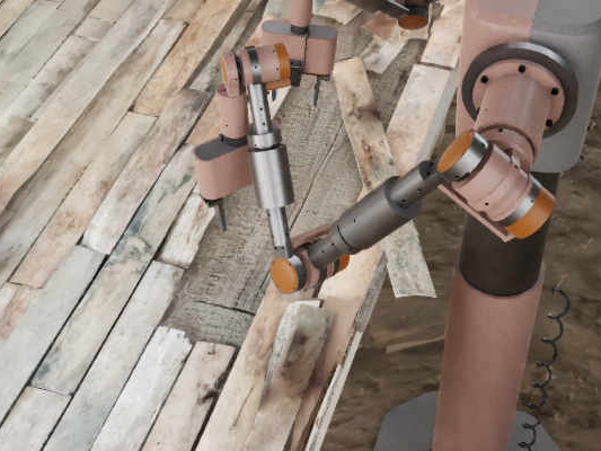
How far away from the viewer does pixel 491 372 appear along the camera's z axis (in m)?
2.069

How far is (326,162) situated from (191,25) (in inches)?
23.47

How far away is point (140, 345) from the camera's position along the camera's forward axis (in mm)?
1738

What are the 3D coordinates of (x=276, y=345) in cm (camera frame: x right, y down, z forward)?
(-4.1, 20.7, 170.5)

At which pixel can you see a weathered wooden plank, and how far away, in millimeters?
(106, 227), 1944 millimeters

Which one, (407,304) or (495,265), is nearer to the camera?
(495,265)

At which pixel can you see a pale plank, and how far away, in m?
(406, 116), 2.154 m

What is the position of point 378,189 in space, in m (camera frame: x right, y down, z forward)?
(0.109, -0.050, 1.388)

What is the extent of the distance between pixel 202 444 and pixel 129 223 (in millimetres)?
546

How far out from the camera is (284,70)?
4.758 ft

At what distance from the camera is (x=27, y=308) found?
1.816 meters

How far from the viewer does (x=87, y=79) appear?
2.264 m

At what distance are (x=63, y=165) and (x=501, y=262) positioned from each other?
93.0 centimetres

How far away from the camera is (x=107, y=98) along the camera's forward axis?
2243 mm

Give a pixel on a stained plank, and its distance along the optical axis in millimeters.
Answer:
(363, 115), 2138 millimeters

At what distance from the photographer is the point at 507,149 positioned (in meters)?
1.314

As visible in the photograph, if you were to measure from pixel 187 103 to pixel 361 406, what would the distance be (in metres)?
1.007

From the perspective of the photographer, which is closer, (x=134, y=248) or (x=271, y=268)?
(x=271, y=268)

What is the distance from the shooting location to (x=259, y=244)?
1.918m
